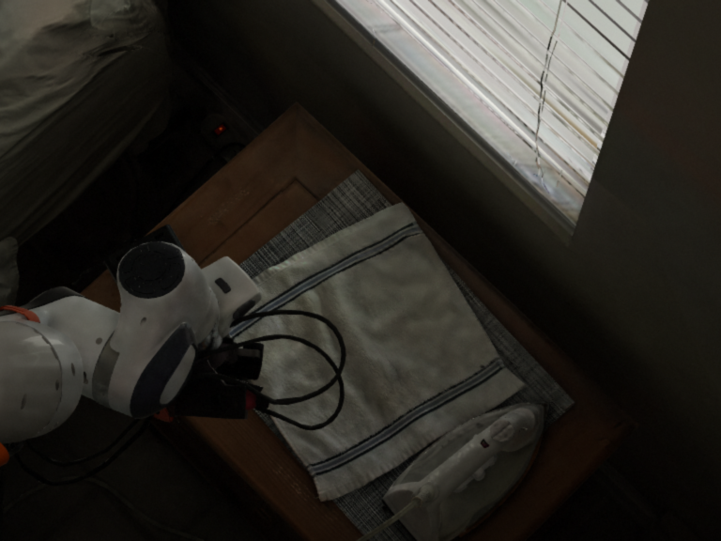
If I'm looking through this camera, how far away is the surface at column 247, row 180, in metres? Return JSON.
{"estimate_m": 2.44}
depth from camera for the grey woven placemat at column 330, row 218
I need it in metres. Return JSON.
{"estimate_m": 2.42}
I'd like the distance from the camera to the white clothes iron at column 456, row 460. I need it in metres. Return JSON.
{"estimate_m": 2.18}
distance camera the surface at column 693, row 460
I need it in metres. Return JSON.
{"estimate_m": 2.51}
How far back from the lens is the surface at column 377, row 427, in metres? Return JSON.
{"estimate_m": 2.32}
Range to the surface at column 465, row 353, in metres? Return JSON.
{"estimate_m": 2.35}
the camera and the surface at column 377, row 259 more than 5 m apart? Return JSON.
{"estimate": false}
